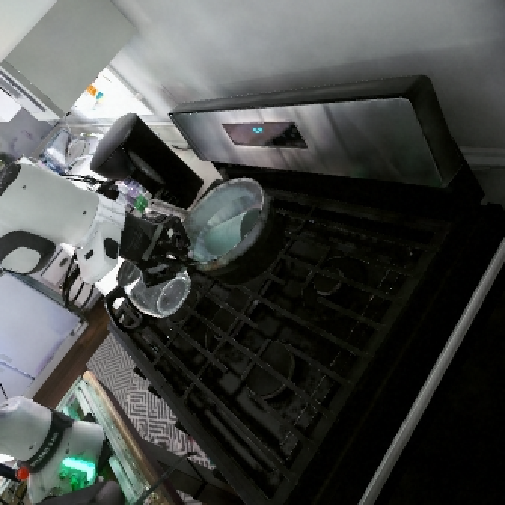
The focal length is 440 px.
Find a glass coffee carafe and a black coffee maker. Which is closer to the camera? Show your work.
Glass coffee carafe: pixel (172, 297), depth ≈ 102.4 cm
Black coffee maker: pixel (149, 156), depth ≈ 132.3 cm
Compare the depths: 102.4 < 132.3
Closer to the camera: glass coffee carafe
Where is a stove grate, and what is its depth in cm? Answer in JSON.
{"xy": [149, 367], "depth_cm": 99.6}
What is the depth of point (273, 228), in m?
0.749
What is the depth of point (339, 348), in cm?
77.5
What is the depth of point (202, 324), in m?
1.060
